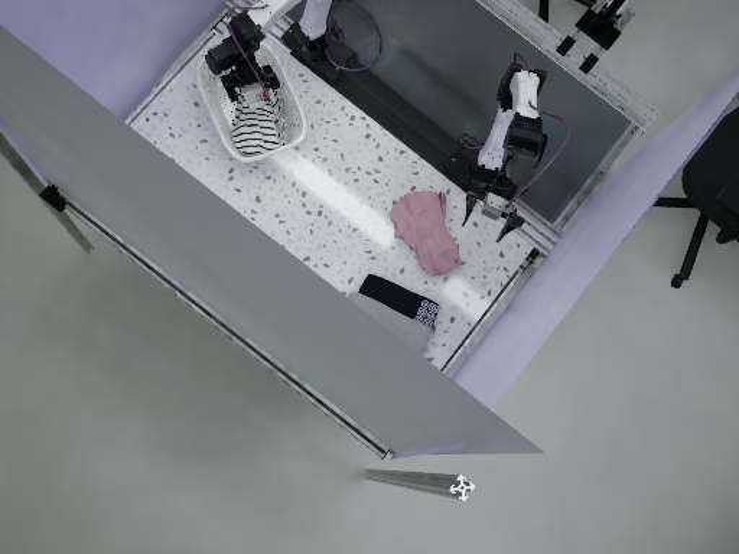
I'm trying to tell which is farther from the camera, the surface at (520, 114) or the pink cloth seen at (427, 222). the pink cloth seen at (427, 222)
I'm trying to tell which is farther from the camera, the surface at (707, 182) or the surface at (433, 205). the surface at (707, 182)
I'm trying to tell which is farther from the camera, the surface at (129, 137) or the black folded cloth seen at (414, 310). the black folded cloth seen at (414, 310)
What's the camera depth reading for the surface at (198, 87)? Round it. 228 centimeters
